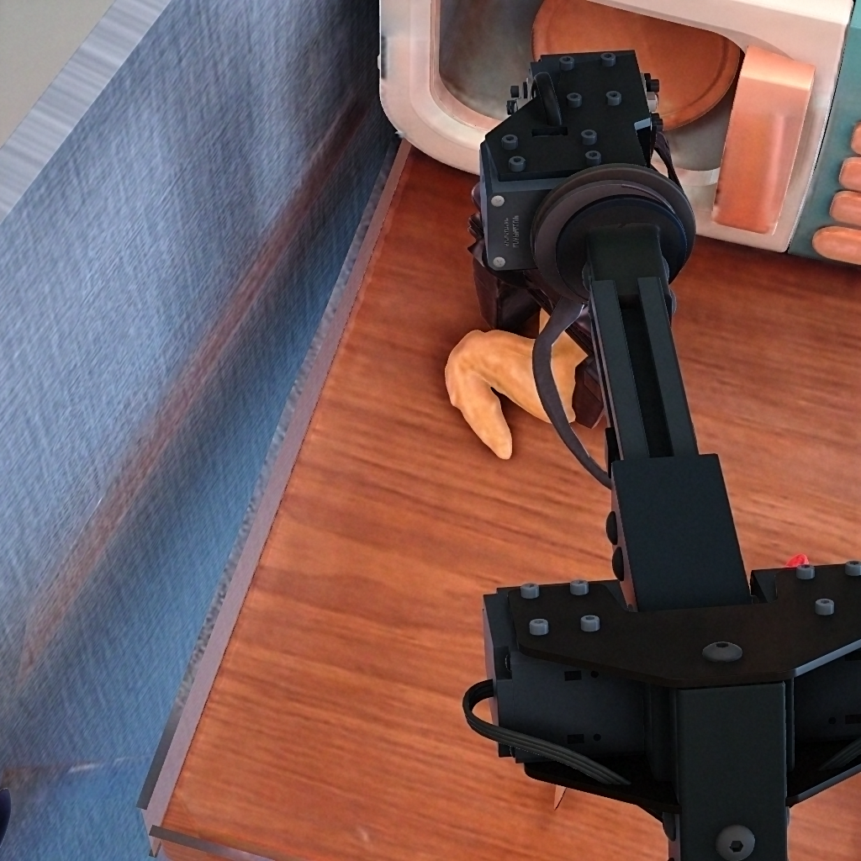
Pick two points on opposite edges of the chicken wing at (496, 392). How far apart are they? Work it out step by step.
Real size ≈ 4.8 cm
Edge pixels: (485, 332), (509, 458)
Size in pixels = sqrt((509 - 485)^2 + (458 - 332)^2) = 128 px
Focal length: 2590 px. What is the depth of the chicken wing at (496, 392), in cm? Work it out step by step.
Distance = focal length * real size / size in pixels = 2590 * 4.8 / 128 = 97.1 cm
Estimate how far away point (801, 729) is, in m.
0.607
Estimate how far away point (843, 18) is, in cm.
88.3
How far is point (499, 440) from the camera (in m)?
0.968
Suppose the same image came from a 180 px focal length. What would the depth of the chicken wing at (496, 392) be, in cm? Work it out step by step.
Distance = focal length * real size / size in pixels = 180 * 4.8 / 128 = 6.8 cm
